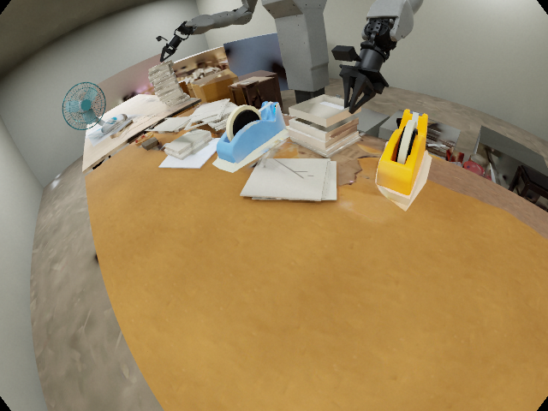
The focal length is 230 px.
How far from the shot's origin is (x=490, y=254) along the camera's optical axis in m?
0.24

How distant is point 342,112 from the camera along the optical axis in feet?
1.46

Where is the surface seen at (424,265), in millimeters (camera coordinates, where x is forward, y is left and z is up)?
(267, -210, -83)

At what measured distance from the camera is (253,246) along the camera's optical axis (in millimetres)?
351

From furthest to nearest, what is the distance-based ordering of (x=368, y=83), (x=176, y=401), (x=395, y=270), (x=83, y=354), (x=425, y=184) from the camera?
(x=83, y=354), (x=368, y=83), (x=425, y=184), (x=395, y=270), (x=176, y=401)

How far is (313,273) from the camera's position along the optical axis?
0.980 feet

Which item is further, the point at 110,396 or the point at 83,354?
the point at 83,354

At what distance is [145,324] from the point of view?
0.27m

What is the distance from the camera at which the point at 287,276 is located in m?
0.30

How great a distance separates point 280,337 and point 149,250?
28.7 cm

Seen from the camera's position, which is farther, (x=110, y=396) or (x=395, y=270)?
(x=110, y=396)

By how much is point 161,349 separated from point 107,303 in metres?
1.53

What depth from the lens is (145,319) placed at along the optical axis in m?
0.28

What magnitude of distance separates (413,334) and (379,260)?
11.4 cm

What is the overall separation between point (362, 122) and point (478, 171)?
1.14 meters

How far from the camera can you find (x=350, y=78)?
422mm

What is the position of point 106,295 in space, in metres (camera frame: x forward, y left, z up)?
(1.292, 1.236, -0.667)
